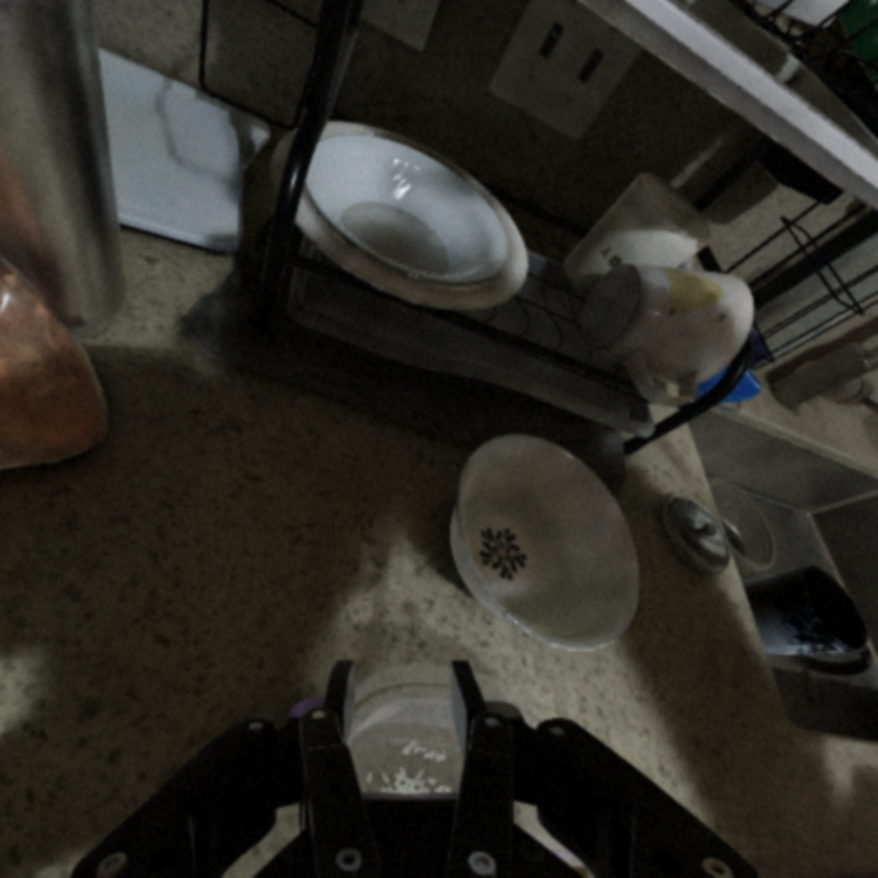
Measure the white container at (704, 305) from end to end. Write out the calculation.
Physical size ~ 13.1 cm
Edges: (614, 268), (725, 367)
Size in the image = sqrt((725 - 614)**2 + (367 - 268)**2) = 149 px
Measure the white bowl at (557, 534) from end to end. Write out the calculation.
Physical size ~ 14.7 cm
Edges: (457, 483), (638, 603)
Size in the image = sqrt((638 - 457)**2 + (603 - 483)**2) = 217 px
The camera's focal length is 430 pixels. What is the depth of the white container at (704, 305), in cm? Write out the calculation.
Depth = focal length * physical size / size in the image = 430 * 13.1 / 149 = 37.8 cm
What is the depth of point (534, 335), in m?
0.462
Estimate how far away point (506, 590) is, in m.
0.326
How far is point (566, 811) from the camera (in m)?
0.126
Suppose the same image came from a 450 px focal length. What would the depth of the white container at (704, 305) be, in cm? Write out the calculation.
Depth = focal length * physical size / size in the image = 450 * 13.1 / 149 = 39.6 cm
